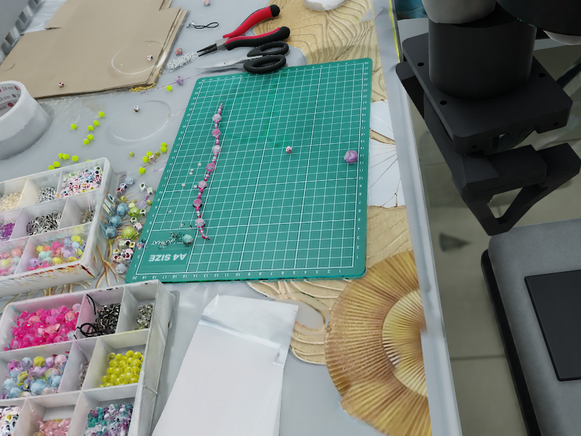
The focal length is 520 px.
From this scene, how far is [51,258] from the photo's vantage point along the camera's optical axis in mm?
501

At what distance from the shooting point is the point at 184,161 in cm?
56.4

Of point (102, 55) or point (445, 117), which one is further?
point (102, 55)

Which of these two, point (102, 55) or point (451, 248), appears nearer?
point (102, 55)

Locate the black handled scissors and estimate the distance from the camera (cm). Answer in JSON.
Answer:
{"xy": [255, 54], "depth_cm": 65.4}

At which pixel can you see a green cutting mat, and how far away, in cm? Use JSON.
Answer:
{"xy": [266, 208], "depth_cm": 49.4}

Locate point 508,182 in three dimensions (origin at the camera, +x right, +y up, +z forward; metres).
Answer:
(0.118, 0.019, 0.280)

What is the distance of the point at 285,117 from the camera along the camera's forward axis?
1.874 ft

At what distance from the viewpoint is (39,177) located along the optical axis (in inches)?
22.45

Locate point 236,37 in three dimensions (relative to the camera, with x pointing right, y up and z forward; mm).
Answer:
(-71, 235, 683)

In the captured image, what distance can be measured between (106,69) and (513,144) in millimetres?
905

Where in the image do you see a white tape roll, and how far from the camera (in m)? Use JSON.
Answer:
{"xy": [10, 87], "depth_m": 0.672}

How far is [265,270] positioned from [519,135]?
939 mm

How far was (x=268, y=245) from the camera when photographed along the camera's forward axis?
46.5cm

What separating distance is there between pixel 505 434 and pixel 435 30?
0.940 m

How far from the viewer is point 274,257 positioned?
455 mm

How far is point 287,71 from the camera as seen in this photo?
624 mm

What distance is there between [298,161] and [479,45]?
278mm

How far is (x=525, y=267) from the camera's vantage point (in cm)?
97.0

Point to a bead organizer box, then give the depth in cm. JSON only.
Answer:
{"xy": [92, 235], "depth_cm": 49.3}

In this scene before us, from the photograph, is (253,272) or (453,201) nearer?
(253,272)
